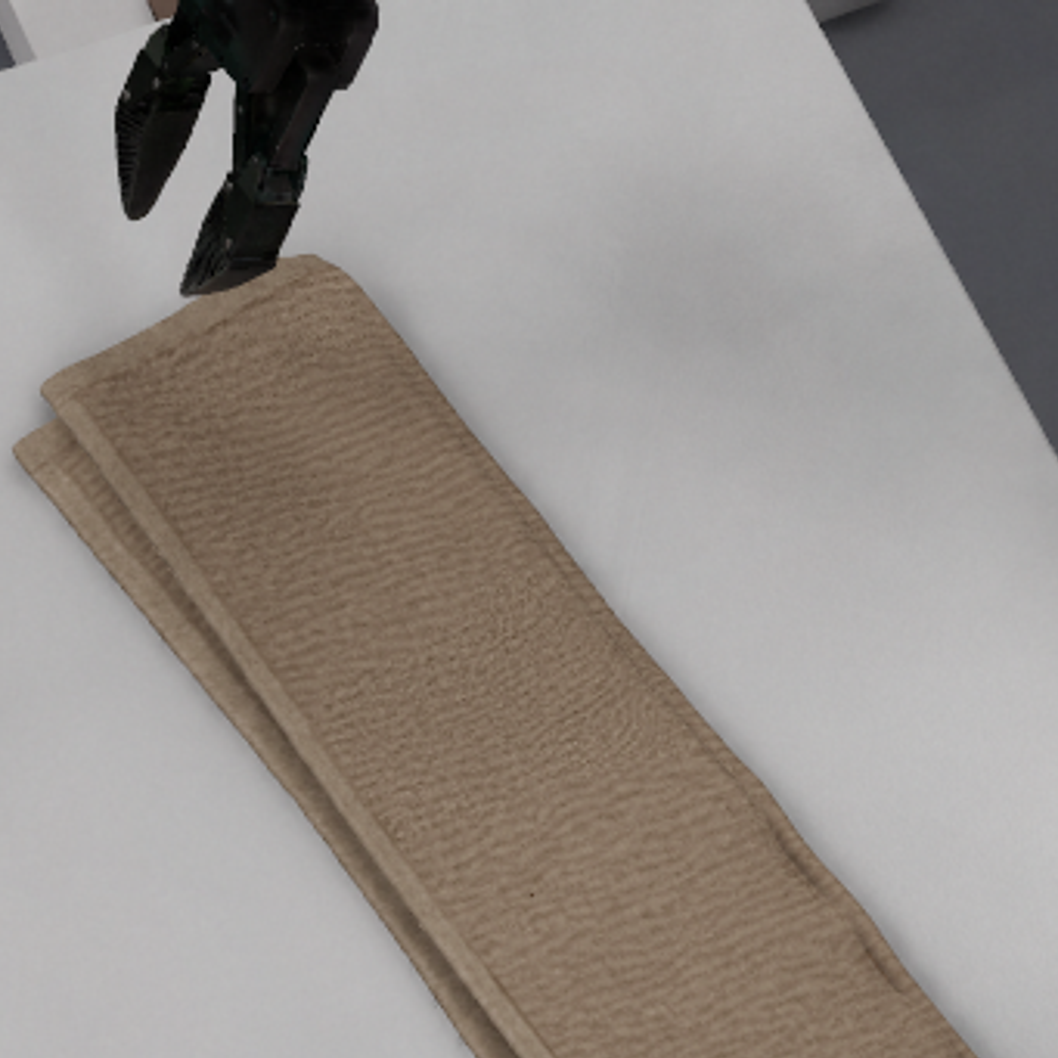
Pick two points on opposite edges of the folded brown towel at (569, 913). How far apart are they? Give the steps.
Real size: about 17.2 cm
Edge pixels: (446, 1016), (747, 768)
Size in the image = sqrt((747 - 446)^2 + (1016 - 768)^2) = 390 px
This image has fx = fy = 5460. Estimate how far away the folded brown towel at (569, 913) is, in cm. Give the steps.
Depth = focal length * real size / size in the image = 5460 * 17.2 / 390 = 240.8 cm
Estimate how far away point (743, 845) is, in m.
2.30
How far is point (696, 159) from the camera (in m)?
2.55
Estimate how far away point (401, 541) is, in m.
2.42
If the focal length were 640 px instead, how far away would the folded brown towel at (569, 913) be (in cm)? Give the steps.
Depth = focal length * real size / size in the image = 640 * 17.2 / 390 = 28.2 cm
